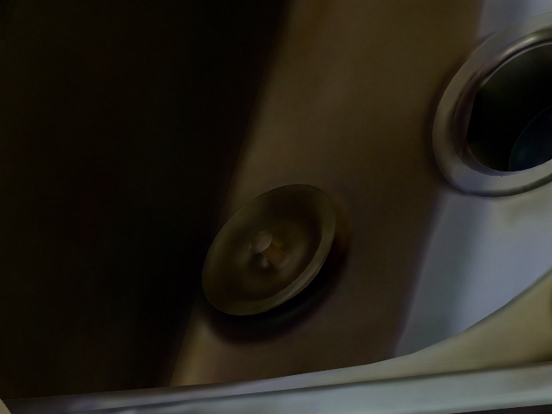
At what distance from the camera does the sink drain plug at (287,223) appear, in centimeters?
111
For the log: distance between point (217,305) and point (266,229), in centimeters?
5
Find the depth of point (309,199). Give it in centimeters.
110
Find the distance between point (270,197) and the camera. Give it in centimeters.
111
So how far away from us is point (266,229) in this picture, in centimeters?
111
